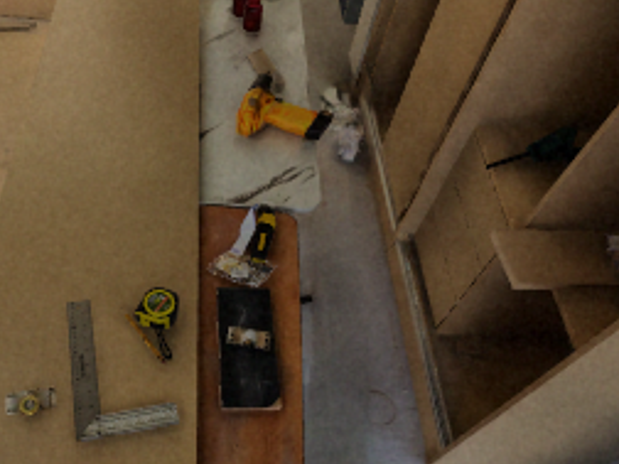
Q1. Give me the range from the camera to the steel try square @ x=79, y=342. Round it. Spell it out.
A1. Eighty-five centimetres.

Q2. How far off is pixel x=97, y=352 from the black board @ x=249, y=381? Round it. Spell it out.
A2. Twenty-seven centimetres.

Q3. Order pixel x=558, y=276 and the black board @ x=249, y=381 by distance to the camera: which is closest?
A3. The black board @ x=249, y=381.

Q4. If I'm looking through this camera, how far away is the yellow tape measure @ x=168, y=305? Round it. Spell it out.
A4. Eighty-nine centimetres.

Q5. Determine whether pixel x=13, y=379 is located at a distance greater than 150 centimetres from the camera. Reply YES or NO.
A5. NO.

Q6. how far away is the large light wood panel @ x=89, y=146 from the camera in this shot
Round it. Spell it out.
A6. One hundred sixteen centimetres.

